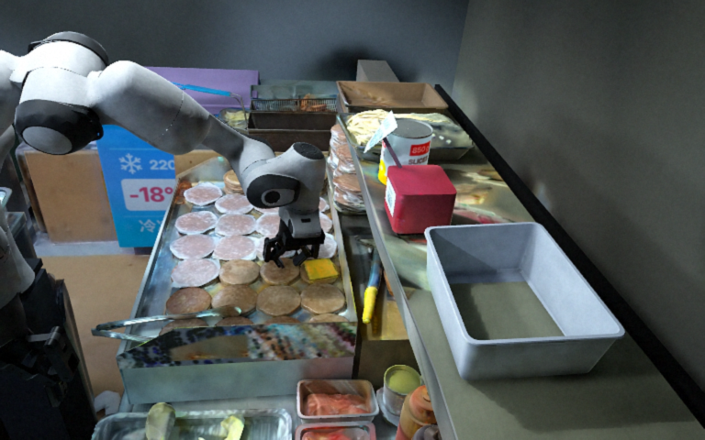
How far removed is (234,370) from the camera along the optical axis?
104.2 cm

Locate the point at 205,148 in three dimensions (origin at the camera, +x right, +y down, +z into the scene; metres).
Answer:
(-0.578, -0.283, 1.976)

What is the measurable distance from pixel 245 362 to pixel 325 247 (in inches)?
15.64

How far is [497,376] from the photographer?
63.0cm

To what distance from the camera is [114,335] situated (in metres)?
1.007

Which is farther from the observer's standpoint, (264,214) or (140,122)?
(264,214)

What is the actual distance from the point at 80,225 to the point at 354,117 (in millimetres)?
2108

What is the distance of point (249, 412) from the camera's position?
1.058m

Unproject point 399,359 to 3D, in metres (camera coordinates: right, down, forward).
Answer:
(0.102, 0.303, 1.092)

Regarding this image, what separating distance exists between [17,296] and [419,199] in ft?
1.898

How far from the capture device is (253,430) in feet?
3.393

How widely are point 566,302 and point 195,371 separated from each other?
72.5 centimetres

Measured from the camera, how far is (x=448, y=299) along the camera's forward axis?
2.099ft

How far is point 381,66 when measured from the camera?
1.738 meters

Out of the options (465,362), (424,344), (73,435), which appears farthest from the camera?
(73,435)

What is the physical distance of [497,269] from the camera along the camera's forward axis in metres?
0.826

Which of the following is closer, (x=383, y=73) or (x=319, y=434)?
(x=319, y=434)
